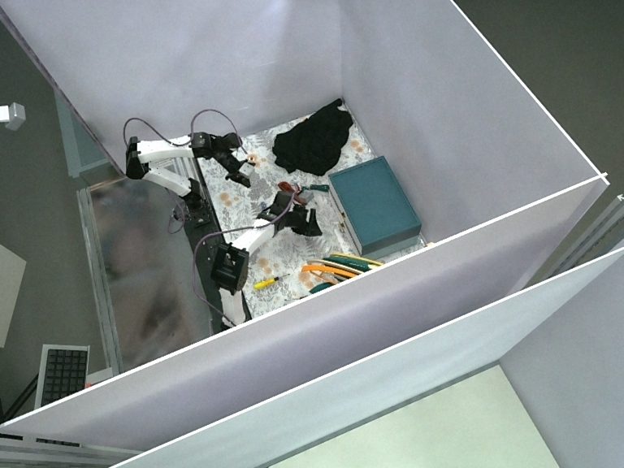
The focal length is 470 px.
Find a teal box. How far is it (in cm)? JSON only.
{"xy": [371, 189], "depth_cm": 176.1}
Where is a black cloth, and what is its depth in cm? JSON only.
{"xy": [318, 153], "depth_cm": 201.6}
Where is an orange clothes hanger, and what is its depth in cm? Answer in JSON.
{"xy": [318, 266], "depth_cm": 129.2}
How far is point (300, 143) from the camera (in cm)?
207.0
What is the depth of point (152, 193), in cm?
203.5
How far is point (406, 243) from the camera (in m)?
1.773
